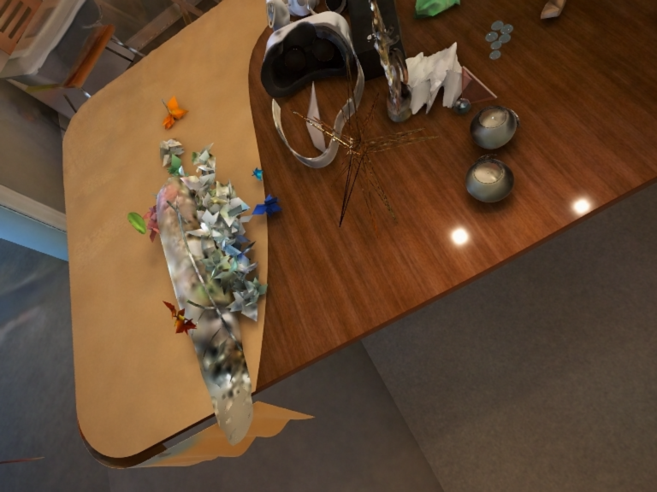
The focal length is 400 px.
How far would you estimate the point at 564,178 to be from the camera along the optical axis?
565 mm

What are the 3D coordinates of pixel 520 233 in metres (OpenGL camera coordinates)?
(0.271, 0.018, -0.559)

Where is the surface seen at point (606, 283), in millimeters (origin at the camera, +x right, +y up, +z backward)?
(842, -113, -1199)

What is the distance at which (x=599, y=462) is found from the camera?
1055 millimetres

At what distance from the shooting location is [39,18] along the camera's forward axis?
2006mm

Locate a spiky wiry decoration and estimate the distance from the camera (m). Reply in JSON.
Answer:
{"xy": [341, 218], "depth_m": 0.540}

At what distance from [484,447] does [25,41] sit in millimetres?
2664

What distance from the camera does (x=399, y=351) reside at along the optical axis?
53.05 inches

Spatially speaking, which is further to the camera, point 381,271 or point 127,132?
point 127,132

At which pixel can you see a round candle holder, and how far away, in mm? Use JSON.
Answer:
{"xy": [484, 194], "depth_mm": 554}

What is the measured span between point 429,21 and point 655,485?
123.9 cm

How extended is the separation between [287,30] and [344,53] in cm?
13.6

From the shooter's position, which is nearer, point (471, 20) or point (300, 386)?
point (471, 20)

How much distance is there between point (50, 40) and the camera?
1.870 metres

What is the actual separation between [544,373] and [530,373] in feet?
0.120

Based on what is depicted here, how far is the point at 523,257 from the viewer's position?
131.3cm

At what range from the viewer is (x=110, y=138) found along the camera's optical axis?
40.82 inches

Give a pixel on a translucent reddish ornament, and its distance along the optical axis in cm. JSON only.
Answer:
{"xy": [469, 90], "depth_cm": 63.3}

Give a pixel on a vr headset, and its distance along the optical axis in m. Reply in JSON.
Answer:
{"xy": [317, 58], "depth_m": 0.803}

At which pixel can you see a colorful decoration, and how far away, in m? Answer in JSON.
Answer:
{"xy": [204, 272], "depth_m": 0.675}

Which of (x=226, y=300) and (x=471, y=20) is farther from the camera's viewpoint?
(x=471, y=20)

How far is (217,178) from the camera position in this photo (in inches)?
32.67

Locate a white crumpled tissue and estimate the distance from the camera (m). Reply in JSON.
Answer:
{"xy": [448, 70], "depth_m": 0.677}
